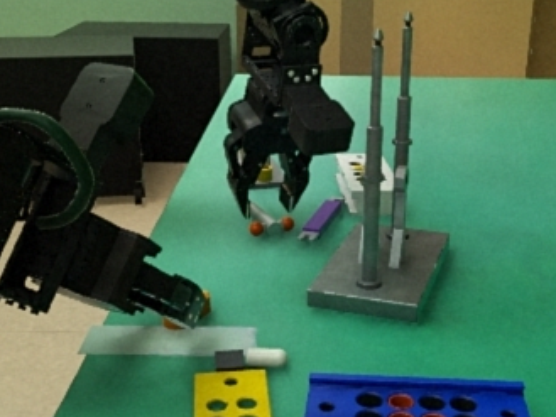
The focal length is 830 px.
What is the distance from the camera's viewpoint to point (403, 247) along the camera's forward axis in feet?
2.555

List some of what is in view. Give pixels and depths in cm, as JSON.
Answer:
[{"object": "cylindrical handle", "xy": [274, 228], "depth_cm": 89.3}, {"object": "purple bar", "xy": [316, 227], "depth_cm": 88.7}]

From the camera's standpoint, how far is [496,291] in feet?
2.504

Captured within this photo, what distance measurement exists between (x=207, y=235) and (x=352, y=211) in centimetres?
17.2

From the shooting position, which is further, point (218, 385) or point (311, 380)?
point (218, 385)

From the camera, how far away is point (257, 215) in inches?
36.23

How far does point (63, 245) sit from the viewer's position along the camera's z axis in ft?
1.813

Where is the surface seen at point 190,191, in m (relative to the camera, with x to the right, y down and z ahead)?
(-0.109, -0.021, 1.037)

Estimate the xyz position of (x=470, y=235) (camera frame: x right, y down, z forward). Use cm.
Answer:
(21.1, 2.9, 89.4)

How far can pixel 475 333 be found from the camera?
68.8 centimetres

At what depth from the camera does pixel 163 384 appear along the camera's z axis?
0.622 meters

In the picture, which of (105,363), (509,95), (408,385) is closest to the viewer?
(408,385)

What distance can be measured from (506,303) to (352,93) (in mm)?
884

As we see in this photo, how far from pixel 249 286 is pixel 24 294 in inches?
10.33

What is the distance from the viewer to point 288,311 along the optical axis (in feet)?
2.395

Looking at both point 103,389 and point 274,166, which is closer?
point 103,389

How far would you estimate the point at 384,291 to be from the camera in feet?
2.375

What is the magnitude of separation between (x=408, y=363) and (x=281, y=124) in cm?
29.4
